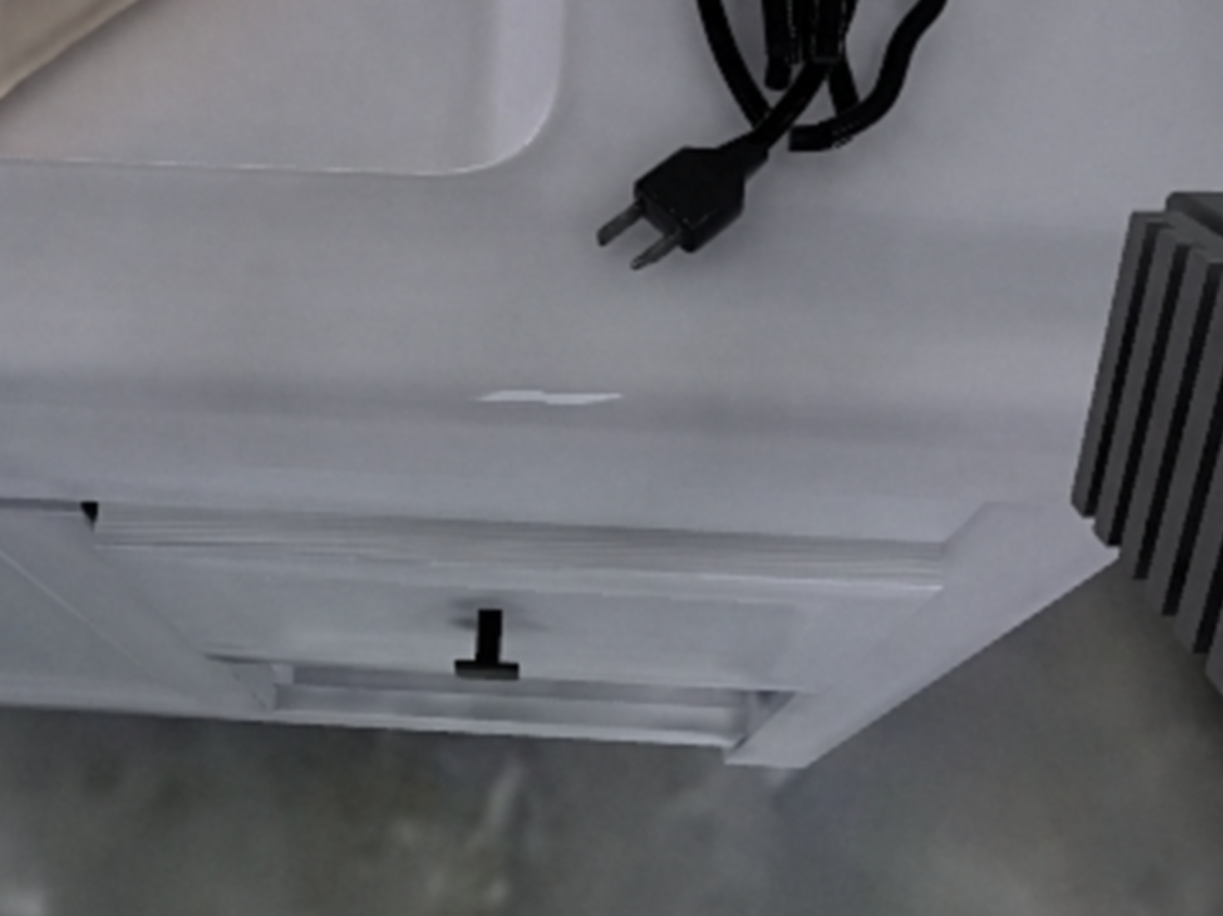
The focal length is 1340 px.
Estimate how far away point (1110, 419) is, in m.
0.091
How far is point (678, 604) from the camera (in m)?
0.522
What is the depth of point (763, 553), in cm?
46.8
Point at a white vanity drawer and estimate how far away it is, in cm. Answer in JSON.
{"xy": [281, 604], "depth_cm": 55.8}
